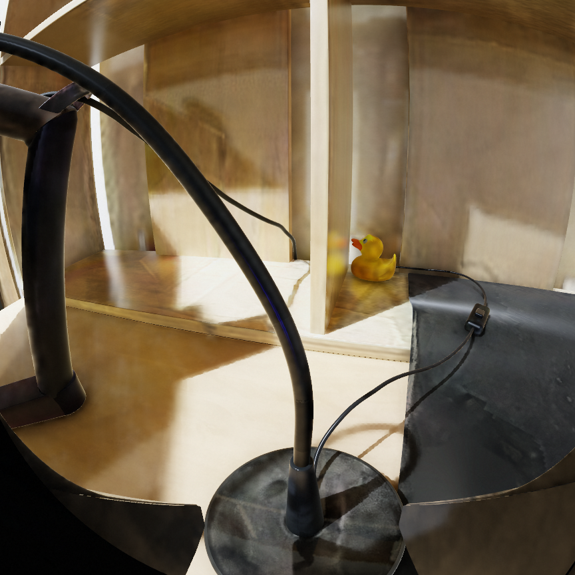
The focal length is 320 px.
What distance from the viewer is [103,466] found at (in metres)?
0.197

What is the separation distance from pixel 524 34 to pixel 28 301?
2.369ft

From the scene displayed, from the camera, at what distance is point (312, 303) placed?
0.334 m

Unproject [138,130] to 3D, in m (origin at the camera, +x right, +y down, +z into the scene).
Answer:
(-0.047, -0.049, 0.085)

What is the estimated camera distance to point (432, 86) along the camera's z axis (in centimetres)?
38.6

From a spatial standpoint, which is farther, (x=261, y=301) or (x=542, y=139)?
(x=542, y=139)

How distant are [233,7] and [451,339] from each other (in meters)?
0.573

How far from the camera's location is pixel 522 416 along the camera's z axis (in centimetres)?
21.8

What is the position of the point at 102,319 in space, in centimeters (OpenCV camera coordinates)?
(-27.4, 4.6, 42.0)

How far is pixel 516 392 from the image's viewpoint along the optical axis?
24.3 centimetres

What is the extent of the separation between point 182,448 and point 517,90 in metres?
0.630

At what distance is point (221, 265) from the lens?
56.3 centimetres

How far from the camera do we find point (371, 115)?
48.2 cm

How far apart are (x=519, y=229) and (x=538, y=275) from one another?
9.4cm

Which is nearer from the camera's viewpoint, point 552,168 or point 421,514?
point 421,514

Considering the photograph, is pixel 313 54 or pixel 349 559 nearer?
pixel 349 559

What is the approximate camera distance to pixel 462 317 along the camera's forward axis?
12.61 inches
